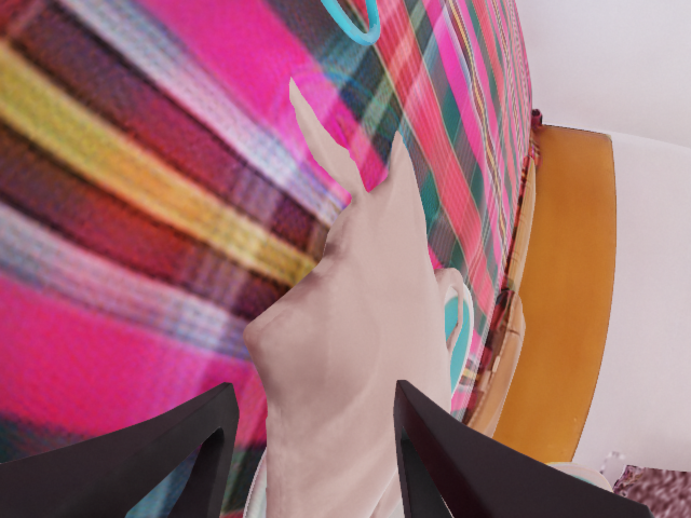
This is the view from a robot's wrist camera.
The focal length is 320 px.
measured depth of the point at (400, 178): 17.0 centimetres.
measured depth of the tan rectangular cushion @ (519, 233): 76.4 centimetres.
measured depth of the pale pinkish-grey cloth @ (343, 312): 10.6 centimetres.
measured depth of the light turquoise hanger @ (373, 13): 11.6 centimetres.
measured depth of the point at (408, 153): 18.2 centimetres.
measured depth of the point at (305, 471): 8.5 centimetres.
